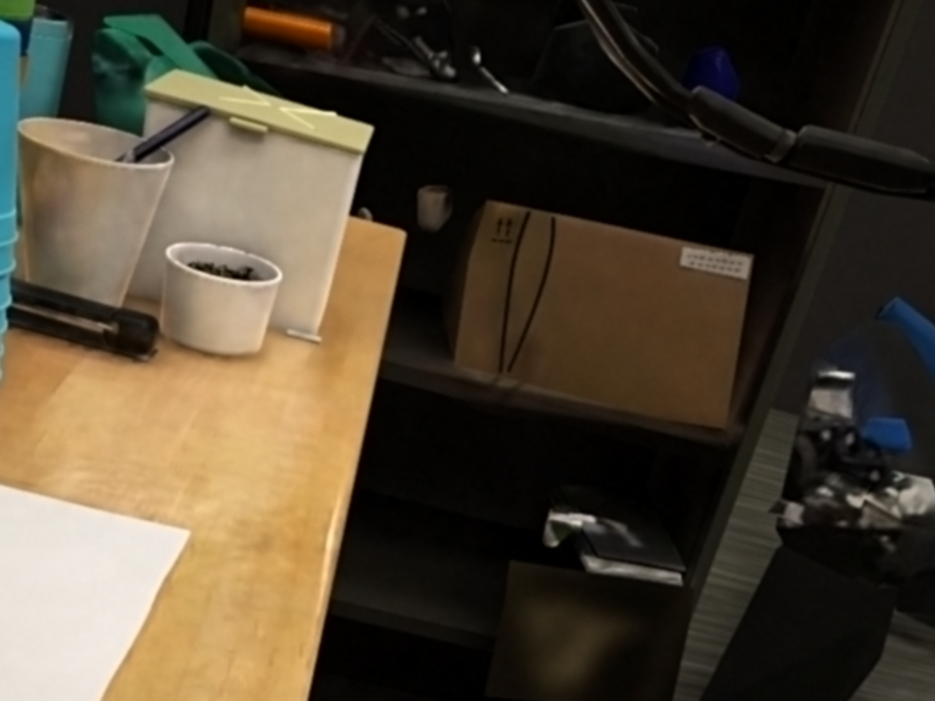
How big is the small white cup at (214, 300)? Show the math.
True size ≈ 7.4 cm
Edges: (163, 287), (269, 314)
Apparent size = √((269 - 163)² + (314 - 287)²) = 109 px
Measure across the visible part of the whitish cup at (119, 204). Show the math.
True size ≈ 12.0 cm
Edges: (114, 129), (125, 292)
Apparent size = √((125 - 114)² + (292 - 129)²) = 163 px
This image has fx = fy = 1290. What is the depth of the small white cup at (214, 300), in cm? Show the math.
Distance = focal length × true size / apparent size = 1290 × 7.4 / 109 = 87.6 cm
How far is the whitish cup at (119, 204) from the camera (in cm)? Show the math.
Distance = focal length × true size / apparent size = 1290 × 12.0 / 163 = 95.0 cm
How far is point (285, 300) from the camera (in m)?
0.981
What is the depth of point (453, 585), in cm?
203.2
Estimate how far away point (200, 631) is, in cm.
58.7
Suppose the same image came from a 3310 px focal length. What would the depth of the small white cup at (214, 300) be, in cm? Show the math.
Distance = focal length × true size / apparent size = 3310 × 7.4 / 109 = 224.7 cm
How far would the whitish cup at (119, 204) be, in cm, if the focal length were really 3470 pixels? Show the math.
Distance = focal length × true size / apparent size = 3470 × 12.0 / 163 = 255.5 cm
